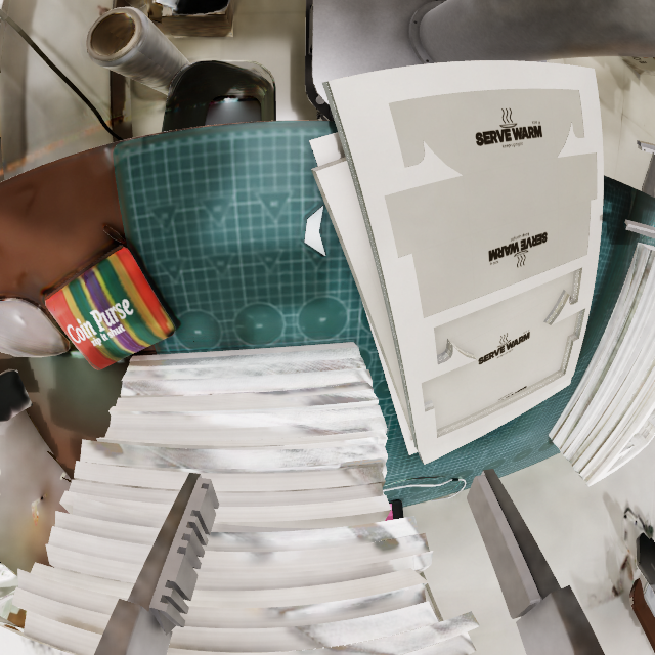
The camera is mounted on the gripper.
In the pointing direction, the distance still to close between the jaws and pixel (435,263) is 19 cm.
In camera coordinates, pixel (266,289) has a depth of 26 cm.
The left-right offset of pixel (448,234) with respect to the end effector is 9 cm to the right.
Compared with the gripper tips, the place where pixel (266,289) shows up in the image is higher.
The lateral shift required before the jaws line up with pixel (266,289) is 6 cm to the left.
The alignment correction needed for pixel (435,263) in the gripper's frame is 8 cm to the right and 3 cm up.
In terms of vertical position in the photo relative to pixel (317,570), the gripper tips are further up.
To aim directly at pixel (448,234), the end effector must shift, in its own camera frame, up.
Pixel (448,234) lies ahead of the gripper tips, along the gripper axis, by 19 cm.
